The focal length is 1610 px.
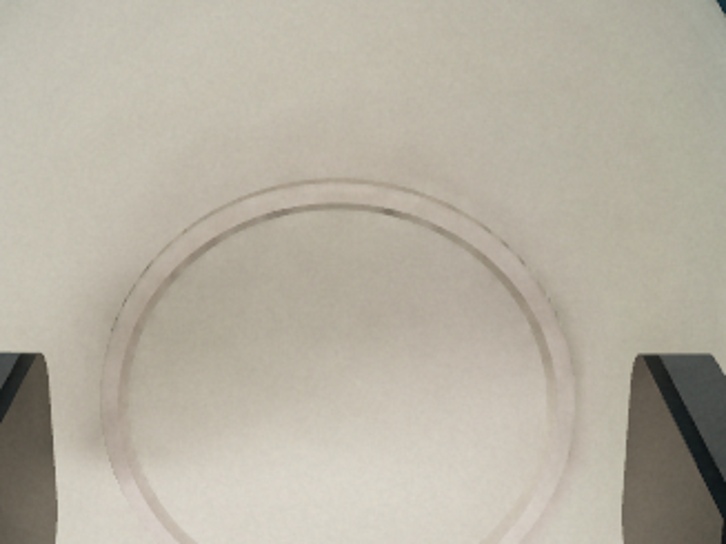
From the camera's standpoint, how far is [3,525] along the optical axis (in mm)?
136

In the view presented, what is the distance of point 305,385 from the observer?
6.53 inches

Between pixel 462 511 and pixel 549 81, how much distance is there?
0.046 meters

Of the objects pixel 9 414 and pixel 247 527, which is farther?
pixel 247 527

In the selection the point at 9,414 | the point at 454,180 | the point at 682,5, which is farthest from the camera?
the point at 682,5

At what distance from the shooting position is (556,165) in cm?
16.4

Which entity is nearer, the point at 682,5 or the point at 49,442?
the point at 49,442

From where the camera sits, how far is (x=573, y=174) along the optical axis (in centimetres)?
16.4

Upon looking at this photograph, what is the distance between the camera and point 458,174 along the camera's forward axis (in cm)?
16.1

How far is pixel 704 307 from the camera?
0.573 feet

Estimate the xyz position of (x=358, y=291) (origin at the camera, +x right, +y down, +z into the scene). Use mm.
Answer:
(0, 2, 163)

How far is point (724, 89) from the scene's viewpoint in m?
0.184

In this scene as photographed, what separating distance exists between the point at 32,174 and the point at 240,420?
0.034 metres

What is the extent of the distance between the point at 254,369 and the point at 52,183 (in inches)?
1.12

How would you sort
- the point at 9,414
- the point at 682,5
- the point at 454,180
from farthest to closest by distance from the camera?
the point at 682,5 > the point at 454,180 > the point at 9,414

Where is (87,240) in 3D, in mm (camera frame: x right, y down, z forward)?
(-28, -3, 164)

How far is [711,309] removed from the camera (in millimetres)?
175

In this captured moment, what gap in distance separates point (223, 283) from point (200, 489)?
0.077ft

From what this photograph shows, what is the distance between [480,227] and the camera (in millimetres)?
160

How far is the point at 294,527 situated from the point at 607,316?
0.040 m

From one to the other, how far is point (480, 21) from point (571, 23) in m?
0.011

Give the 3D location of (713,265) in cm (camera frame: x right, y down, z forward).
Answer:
(3.8, -0.1, 17.5)
